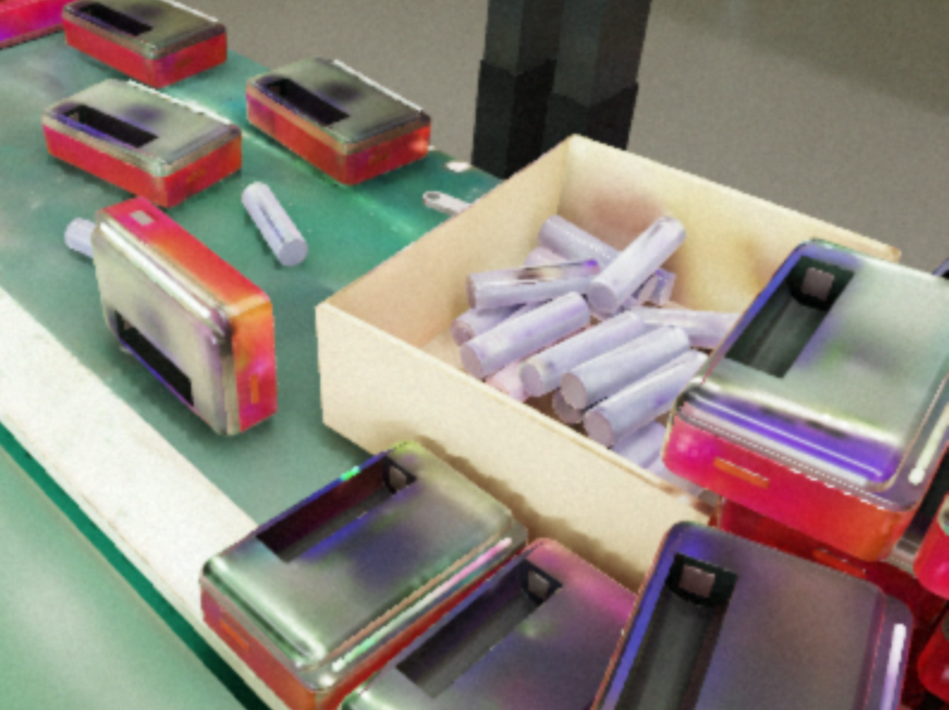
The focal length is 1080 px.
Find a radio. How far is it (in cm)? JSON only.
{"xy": [166, 271], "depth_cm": 47.7}
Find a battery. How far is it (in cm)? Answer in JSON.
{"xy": [276, 223], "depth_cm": 60.3}
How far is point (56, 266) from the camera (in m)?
0.603
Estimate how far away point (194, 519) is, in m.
0.458
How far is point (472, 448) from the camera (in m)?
0.435
